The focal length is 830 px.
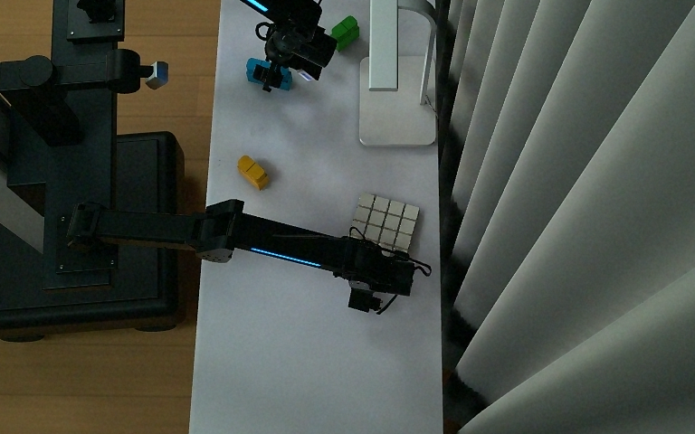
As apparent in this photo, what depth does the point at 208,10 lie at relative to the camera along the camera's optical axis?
2.749 meters

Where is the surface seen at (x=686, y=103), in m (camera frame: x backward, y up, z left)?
(-0.515, 0.071, -0.211)

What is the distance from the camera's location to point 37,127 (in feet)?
5.255

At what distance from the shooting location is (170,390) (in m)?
2.360

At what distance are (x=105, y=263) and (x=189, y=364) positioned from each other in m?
0.864

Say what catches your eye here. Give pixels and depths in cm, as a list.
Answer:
- green block (351, 27): 179.7 cm
- white lamp stand (388, 101): 178.3 cm
- yellow block (249, 169): 169.8 cm

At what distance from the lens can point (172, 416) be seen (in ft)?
7.667

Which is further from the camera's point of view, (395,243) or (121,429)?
(121,429)

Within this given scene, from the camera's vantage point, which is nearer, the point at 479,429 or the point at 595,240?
the point at 595,240

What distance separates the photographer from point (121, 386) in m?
2.366

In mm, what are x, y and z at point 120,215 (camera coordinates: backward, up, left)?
(-1456, 2, 398)

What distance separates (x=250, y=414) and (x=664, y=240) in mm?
1071

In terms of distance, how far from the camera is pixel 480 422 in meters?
1.325

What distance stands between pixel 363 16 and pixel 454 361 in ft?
3.040

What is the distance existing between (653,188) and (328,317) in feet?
3.564

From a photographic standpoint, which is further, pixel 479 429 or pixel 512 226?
pixel 479 429

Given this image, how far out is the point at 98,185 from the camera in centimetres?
166.5

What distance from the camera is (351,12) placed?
1.875 m
